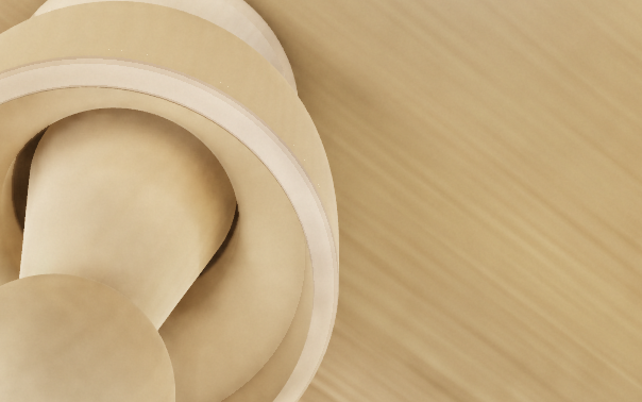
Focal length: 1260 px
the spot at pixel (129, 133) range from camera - 136 millimeters
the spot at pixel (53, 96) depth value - 128 millimeters
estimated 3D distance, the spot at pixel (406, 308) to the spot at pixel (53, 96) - 78 millimeters
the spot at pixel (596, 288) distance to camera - 190 millimeters
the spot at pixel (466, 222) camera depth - 185 millimeters
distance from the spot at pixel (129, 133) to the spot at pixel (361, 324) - 67 millimeters
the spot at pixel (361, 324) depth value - 191 millimeters
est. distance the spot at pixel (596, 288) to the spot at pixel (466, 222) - 23 millimeters
